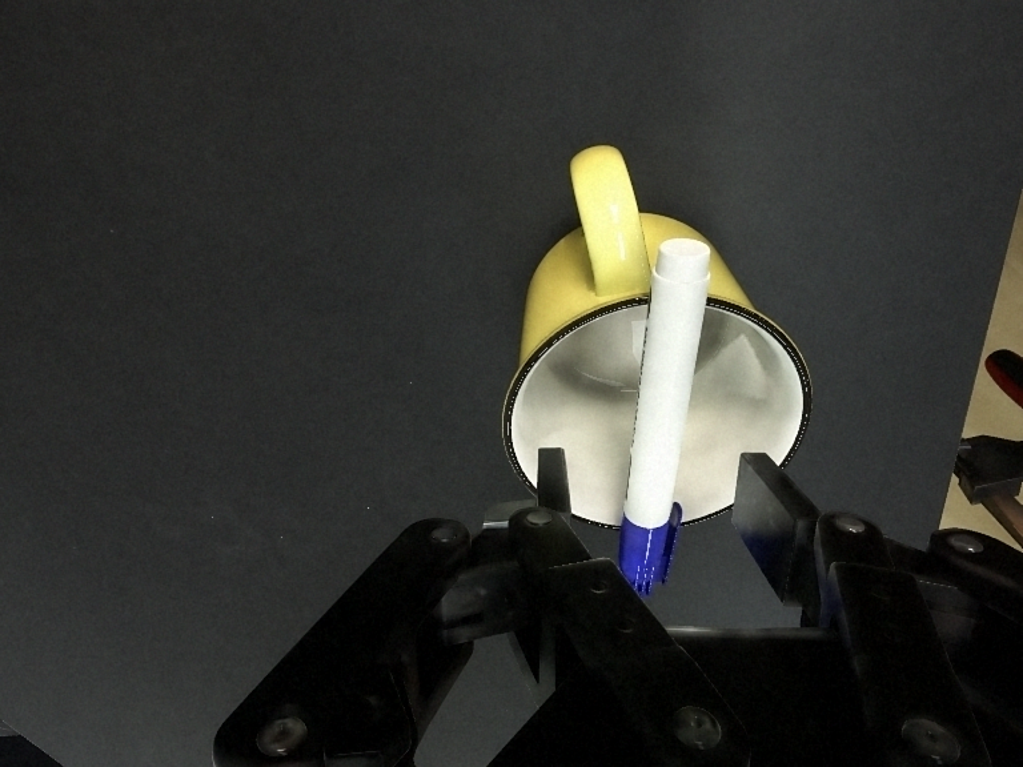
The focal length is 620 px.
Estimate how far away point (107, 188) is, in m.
0.248
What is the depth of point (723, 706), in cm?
7.2
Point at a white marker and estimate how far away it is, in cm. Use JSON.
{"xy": [660, 440], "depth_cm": 18.1}
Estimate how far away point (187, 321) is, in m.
0.282
